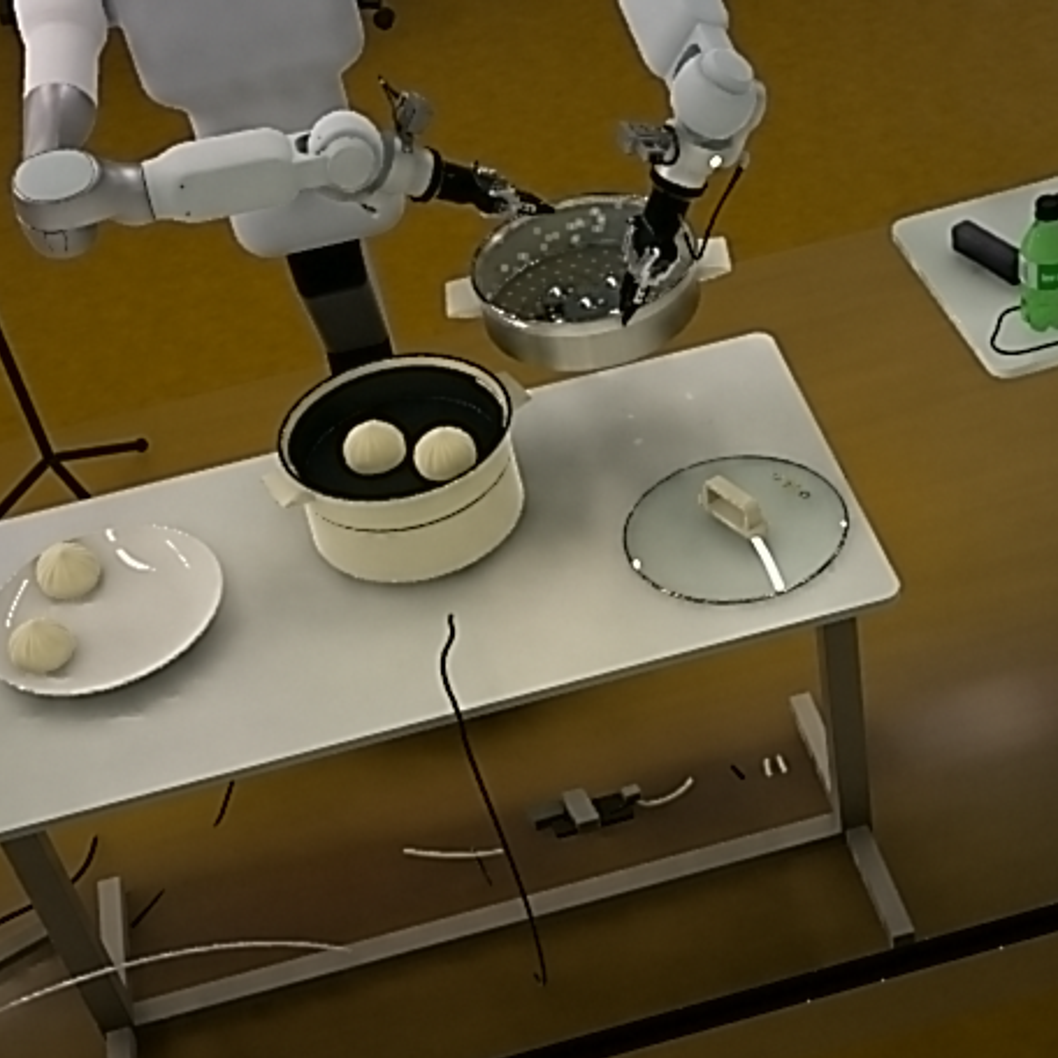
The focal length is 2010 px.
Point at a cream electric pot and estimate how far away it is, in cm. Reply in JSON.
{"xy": [395, 548], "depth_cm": 250.9}
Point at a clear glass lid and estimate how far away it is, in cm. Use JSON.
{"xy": [706, 509], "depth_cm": 254.9}
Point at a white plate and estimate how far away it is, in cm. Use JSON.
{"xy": [149, 606], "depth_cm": 257.2}
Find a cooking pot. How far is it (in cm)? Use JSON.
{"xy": [448, 386], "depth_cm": 265.7}
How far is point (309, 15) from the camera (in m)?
2.61
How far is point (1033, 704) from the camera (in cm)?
328.6
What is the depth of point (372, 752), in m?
3.40
